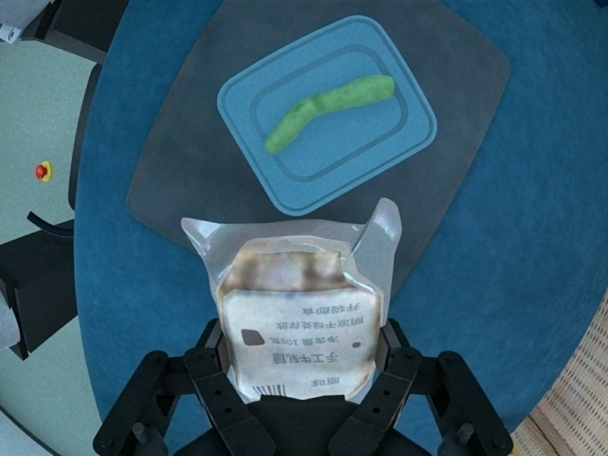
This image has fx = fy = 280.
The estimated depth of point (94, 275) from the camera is 22.8 cm.
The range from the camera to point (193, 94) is 18.6 cm.
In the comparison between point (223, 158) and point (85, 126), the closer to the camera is point (223, 158).
